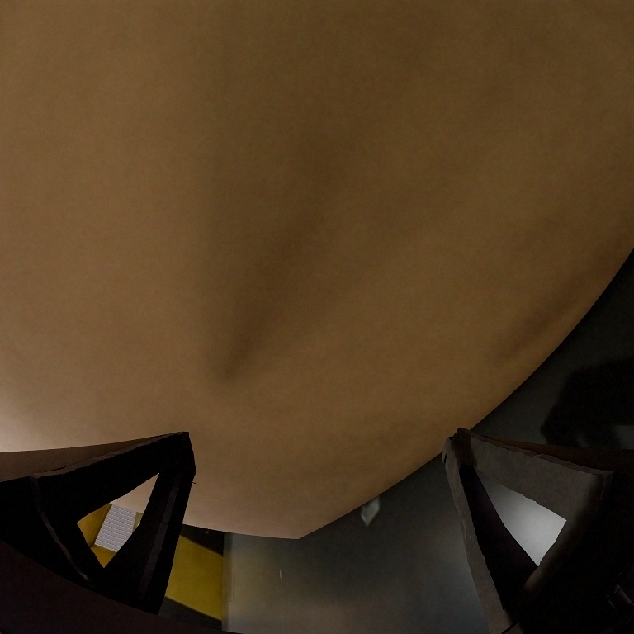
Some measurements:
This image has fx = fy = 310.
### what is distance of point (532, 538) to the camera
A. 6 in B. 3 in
B

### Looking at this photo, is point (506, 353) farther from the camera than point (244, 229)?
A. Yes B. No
A

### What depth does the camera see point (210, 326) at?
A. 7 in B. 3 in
B

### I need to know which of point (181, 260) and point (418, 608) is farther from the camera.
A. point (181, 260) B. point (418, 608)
B

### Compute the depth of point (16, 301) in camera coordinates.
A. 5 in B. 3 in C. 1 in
B

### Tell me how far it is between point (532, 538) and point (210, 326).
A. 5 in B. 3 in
A

